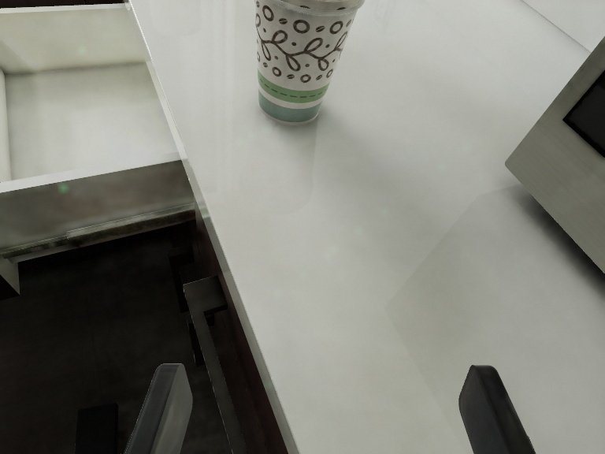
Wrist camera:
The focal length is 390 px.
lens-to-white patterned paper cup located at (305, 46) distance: 300 millimeters
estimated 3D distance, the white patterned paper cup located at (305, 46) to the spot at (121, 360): 1005 millimeters
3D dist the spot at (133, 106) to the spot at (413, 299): 492 millimeters
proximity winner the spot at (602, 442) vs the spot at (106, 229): the spot at (602, 442)
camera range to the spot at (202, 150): 335 millimeters
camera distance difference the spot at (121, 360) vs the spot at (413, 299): 752 millimeters
